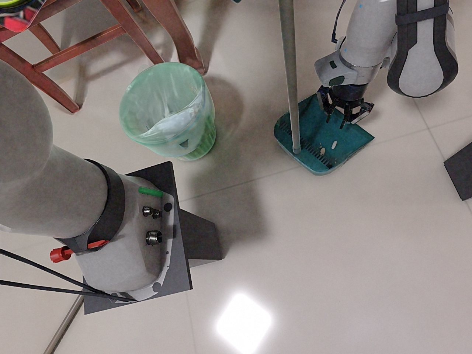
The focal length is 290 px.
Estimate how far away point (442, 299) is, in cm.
71.0
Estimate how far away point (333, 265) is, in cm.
78.6
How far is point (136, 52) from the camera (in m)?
1.166
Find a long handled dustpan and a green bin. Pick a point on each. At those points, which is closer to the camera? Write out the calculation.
Long handled dustpan: pixel (298, 127), depth: about 66.2 cm
Green bin: pixel (169, 135), depth: about 74.2 cm
Depths: 66.2 < 74.2
Closer: long handled dustpan
